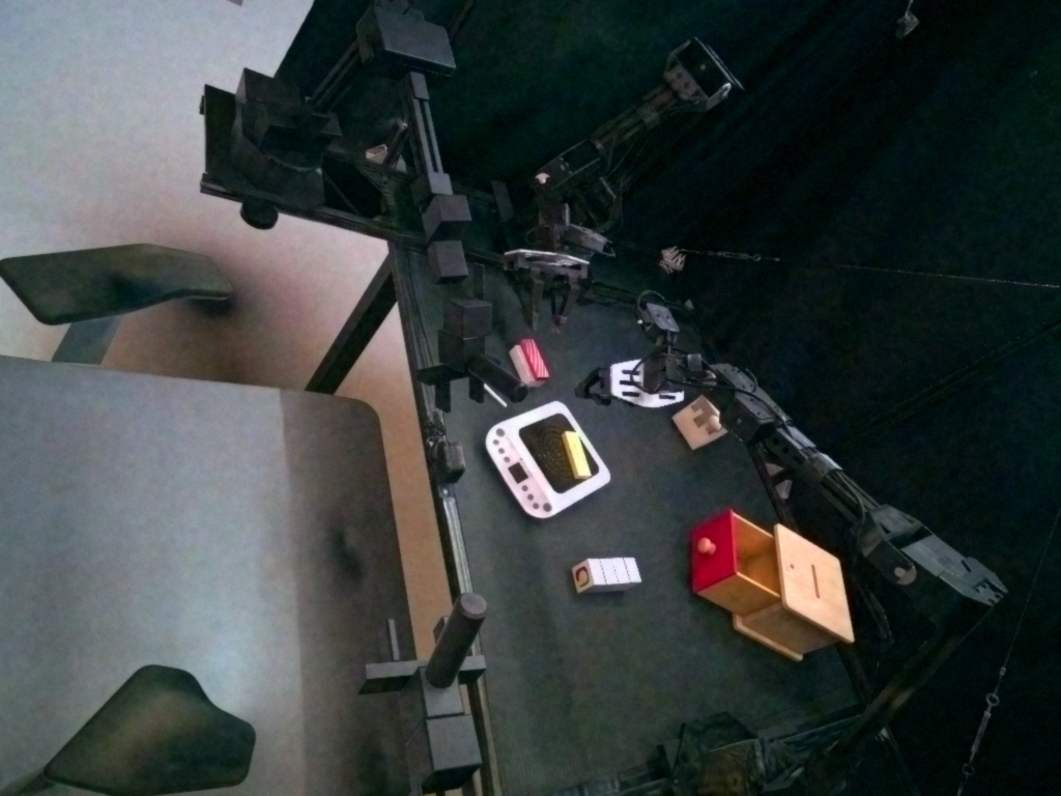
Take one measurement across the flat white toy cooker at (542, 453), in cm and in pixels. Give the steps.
Real size: about 15.3 cm
Opposite edges: (519, 414), (572, 503)
Apparent size = sqrt((572 - 519)^2 + (503 - 414)^2) = 104 px
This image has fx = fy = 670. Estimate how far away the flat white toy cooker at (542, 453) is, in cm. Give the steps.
Depth = focal length * real size / apparent size = 670 * 15.3 / 104 = 98.6 cm
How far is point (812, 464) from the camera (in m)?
0.730
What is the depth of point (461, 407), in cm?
98.4
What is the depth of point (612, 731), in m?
0.836
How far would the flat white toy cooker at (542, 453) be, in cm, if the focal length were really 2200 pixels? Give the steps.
Depth = focal length * real size / apparent size = 2200 * 15.3 / 104 = 323.7 cm
